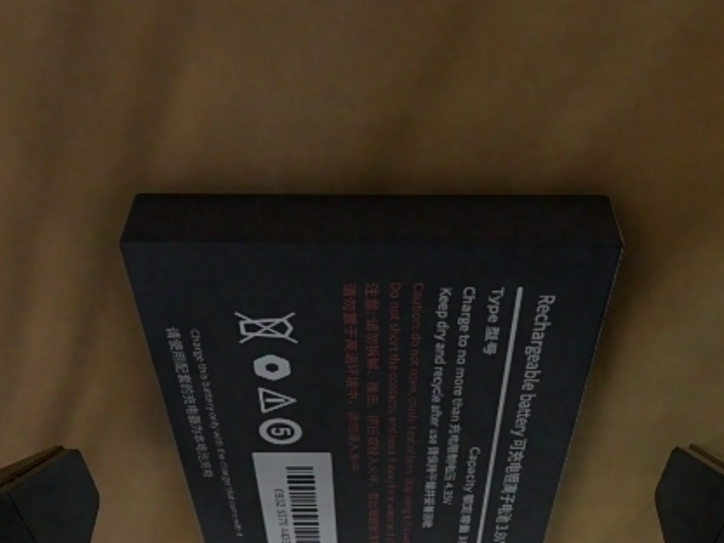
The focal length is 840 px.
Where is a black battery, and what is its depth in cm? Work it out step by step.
Pixel: (303, 359)
Opposite edges: (160, 394), (584, 394)
Size in pixels = 584 - 160 = 424 px
Physical size ~ 4.9 cm
Distance = focal length * physical size / size in pixels = 840 * 4.9 / 424 = 9.7 cm
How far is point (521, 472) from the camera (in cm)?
10.8
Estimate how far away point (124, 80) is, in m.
0.078
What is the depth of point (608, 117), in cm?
8.1
